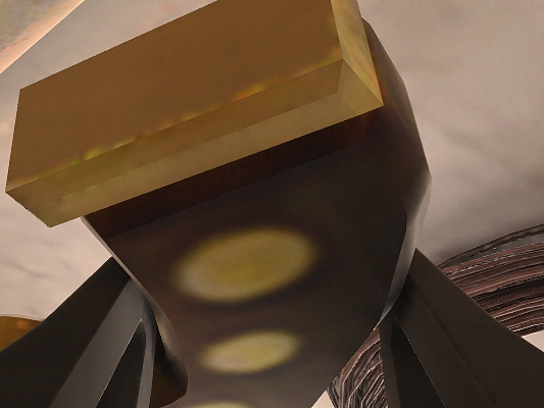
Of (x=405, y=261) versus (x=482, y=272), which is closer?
(x=405, y=261)

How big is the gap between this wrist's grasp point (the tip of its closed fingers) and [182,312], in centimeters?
2.7

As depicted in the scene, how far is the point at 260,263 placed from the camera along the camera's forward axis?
3.31 inches

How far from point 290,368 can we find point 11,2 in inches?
3.58

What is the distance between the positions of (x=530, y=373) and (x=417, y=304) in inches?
0.87

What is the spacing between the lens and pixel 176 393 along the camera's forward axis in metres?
0.111

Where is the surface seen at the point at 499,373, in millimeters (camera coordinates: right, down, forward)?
(24, 18, 68)

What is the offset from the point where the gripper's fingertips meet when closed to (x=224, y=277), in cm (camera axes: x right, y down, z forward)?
(-0.6, 0.0, -3.0)

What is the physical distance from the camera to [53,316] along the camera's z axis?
8.1 centimetres

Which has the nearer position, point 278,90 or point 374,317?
point 278,90

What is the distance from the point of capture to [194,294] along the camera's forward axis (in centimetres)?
8.9

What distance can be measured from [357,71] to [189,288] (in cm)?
3.9

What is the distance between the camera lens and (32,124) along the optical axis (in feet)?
0.260

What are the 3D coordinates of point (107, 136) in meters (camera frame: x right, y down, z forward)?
(-0.018, -0.007, 0.072)

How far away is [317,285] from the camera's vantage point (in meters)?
0.088

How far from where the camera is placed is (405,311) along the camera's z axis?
0.312 ft

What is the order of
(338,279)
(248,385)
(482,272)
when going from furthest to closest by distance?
(482,272) → (248,385) → (338,279)

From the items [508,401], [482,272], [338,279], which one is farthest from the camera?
[482,272]

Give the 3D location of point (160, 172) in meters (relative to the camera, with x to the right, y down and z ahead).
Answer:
(-0.012, -0.003, 0.071)

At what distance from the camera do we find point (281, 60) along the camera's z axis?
0.215ft

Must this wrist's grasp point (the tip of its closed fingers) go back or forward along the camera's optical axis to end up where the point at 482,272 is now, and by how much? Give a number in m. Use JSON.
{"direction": "forward", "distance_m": 0.116}

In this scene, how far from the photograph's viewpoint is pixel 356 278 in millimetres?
87

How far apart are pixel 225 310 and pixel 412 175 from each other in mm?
33

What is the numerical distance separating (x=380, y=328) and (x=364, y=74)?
0.200ft

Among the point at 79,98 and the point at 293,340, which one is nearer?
the point at 79,98

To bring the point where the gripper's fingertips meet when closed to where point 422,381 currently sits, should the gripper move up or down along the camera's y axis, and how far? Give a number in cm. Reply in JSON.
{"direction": "down", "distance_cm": 1.8}

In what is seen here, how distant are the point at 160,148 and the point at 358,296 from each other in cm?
3.7
